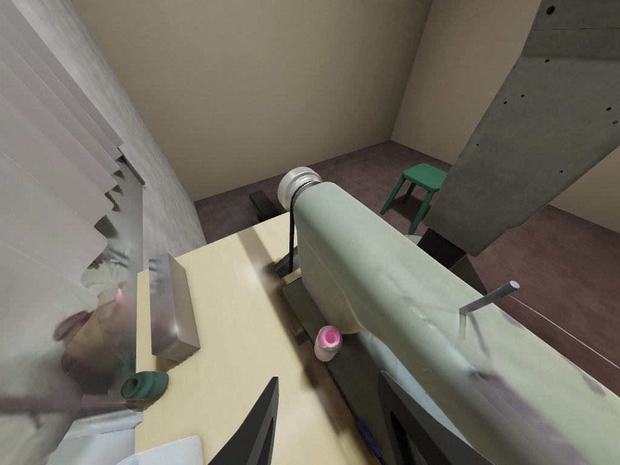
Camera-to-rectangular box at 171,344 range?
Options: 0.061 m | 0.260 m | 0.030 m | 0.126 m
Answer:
0.260 m
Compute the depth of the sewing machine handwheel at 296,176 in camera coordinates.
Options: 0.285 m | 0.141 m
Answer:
0.285 m
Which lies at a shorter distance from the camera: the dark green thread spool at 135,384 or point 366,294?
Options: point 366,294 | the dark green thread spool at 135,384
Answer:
point 366,294
